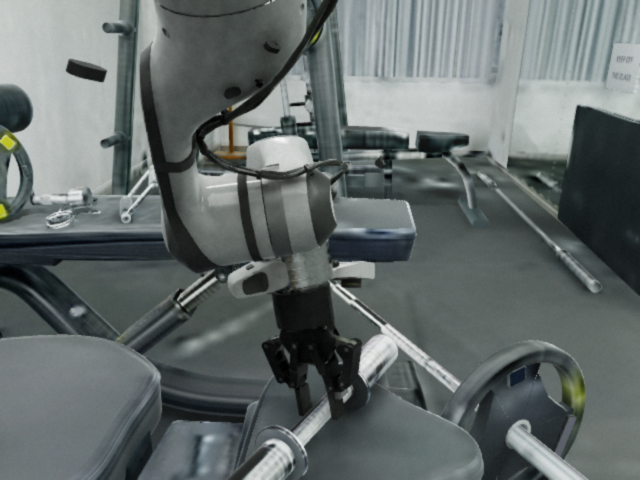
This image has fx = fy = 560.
Compute the norm of the vector from the gym equipment at (81,193) to the spring clip at (48,222). Use centimeters. Round it. Leave out the unit.
13

What's the straight distance from the spot at pixel (450,476) over to the spot at pixel (148,239) in centimeters? Round it. Leave out the unit.
87

the depth at the spot at pixel (311,261) in centimeters? Round it. Leave out the unit.
66

how far away is the gym equipment at (81,193) from the camera in this shot
Use centimeters. Round it. Leave out the unit.
141

From this vantage point, how far off is the spot at pixel (196,41) in centimeters? Round it. Leave out the unit.
38

What is the distance between the spot at pixel (342,222) and the spot at pixel (196,41), measured point to point in centimeters? Round it. Leave out the unit.
96

The spring clip at (48,222) closer than 90 centimeters to the lens?
no

